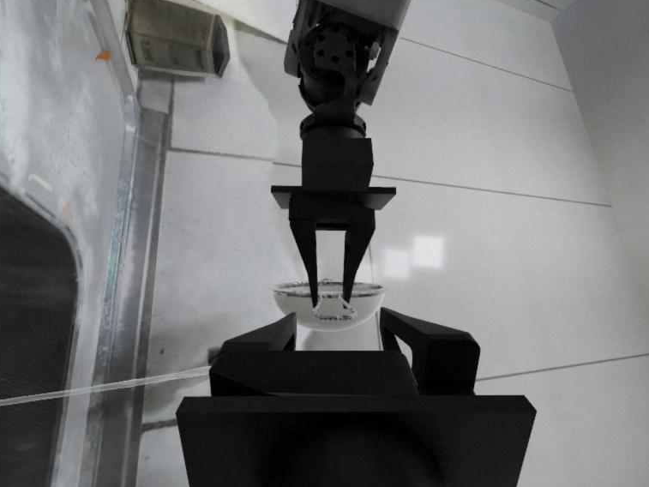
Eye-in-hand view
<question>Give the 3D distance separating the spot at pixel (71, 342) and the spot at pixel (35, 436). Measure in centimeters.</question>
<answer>9.5 centimeters</answer>
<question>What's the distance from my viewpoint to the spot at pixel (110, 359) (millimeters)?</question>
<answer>450 millimeters</answer>
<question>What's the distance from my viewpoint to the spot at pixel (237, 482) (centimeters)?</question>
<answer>9.5 centimeters</answer>
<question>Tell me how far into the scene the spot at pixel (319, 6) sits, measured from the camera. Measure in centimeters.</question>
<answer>29.2 centimeters</answer>
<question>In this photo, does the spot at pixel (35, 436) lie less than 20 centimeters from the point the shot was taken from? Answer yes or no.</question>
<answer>no</answer>
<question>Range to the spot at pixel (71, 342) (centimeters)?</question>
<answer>35.5 centimeters</answer>
